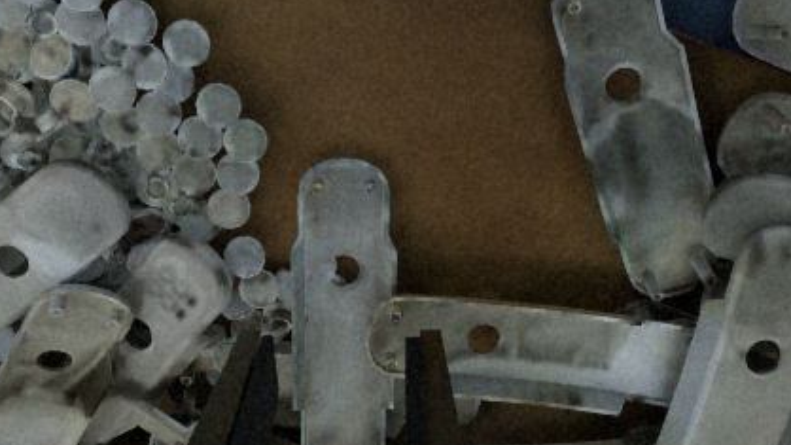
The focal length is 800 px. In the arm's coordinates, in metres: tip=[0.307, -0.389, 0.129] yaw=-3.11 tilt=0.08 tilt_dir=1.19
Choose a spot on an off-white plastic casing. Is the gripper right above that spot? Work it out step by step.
Off-white plastic casing: at (35, 402)
Where the gripper would land: (364, 222)
Offset right in the image ≈ -0.092 m
Offset up in the image ≈ -0.046 m
Image right, in the arm's axes = (cos(yaw), sin(yaw)) = (cos(-3.11), sin(-3.11)) = (-1.000, -0.032)
Image up, in the arm's axes = (-sin(yaw), cos(yaw)) = (0.032, -1.000)
Move = offset right * image right + offset up * image up = -0.092 * (-1.000, -0.032) + (-0.046) * (0.032, -1.000) = (0.091, 0.049) m
New position = tip + move = (0.307, -0.389) + (0.091, 0.049) = (0.398, -0.340) m
Distance to move = sqrt(0.091^2 + 0.049^2) = 0.103 m
Lined up (within 0.02 m)? 0.103 >= 0.02, so no
